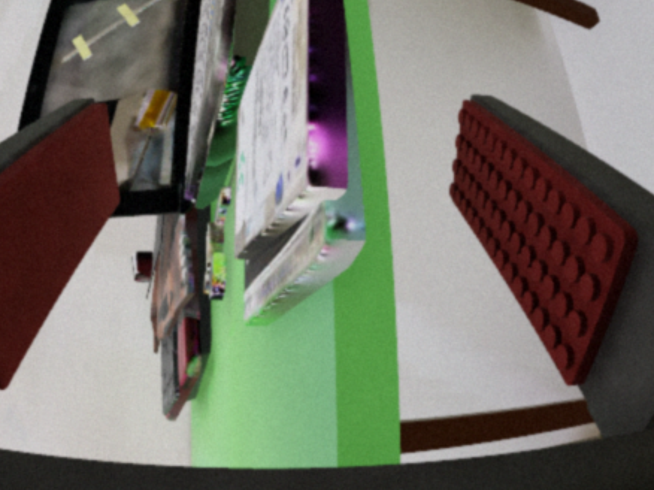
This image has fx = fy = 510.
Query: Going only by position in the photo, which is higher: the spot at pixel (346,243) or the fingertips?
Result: the fingertips
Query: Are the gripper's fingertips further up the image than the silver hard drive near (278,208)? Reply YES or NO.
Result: YES
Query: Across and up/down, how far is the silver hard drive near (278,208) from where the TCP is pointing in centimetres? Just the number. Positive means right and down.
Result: -0.1, 1.8
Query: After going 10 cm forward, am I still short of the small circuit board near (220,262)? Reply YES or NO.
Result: YES
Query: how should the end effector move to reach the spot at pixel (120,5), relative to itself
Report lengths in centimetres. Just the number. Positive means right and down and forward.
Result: -16.2, -1.9, 40.7
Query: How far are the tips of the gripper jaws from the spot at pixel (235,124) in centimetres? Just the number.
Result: 16.2
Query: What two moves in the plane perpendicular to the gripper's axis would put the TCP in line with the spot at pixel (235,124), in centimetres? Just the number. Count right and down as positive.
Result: -2.5, 4.0
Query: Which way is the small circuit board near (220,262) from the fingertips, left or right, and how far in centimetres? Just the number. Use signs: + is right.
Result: -3.9
